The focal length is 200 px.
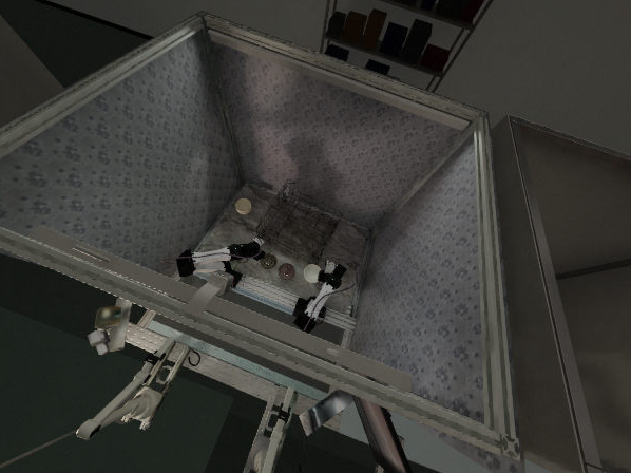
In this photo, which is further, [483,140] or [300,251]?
[300,251]

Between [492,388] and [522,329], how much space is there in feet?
0.713

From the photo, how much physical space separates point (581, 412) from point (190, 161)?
155.3 cm

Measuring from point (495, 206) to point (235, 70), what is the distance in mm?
1236

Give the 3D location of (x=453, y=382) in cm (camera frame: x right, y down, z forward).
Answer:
(34.5, 37.1, 52.0)

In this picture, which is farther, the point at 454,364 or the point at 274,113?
the point at 274,113

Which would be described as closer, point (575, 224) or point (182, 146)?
point (182, 146)

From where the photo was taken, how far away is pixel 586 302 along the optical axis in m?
1.391

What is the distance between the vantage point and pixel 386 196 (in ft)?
4.526

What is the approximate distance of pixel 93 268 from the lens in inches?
14.13

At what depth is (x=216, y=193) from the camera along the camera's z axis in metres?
1.445

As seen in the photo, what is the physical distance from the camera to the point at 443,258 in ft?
2.460

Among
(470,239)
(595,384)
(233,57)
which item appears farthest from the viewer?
(595,384)

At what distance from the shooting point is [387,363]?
2.714 ft

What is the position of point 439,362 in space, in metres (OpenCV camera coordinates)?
(0.350, 0.361, 0.585)

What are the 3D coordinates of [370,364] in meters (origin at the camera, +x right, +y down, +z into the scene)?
(0.128, 0.303, 0.476)

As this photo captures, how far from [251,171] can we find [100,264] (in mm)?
1279

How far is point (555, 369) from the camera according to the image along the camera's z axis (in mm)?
434

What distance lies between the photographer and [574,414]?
15.49 inches

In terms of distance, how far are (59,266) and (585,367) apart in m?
2.416

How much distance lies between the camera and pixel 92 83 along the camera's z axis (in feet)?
1.849

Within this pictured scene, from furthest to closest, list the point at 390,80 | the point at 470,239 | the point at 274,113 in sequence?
the point at 274,113 → the point at 390,80 → the point at 470,239

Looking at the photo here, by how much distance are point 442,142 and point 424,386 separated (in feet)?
3.270
